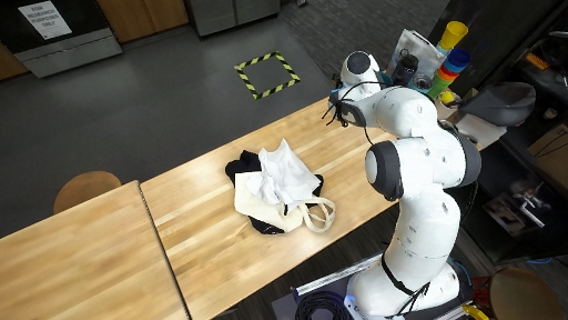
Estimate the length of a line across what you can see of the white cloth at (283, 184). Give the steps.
Actual size ≈ 25.7 cm
Edges: (258, 154), (300, 203)
Size in the image = √((300 − 258)² + (203 − 154)²) = 65 px
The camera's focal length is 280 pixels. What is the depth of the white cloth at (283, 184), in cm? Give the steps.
Depth = focal length × actual size ÷ size in the image = 280 × 25.7 ÷ 65 = 110.7 cm
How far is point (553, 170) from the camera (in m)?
1.530
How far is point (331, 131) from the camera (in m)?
1.323
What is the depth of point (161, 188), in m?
1.163
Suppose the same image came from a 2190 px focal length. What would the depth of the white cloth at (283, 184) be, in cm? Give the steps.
Depth = focal length × actual size ÷ size in the image = 2190 × 25.7 ÷ 65 = 865.9 cm
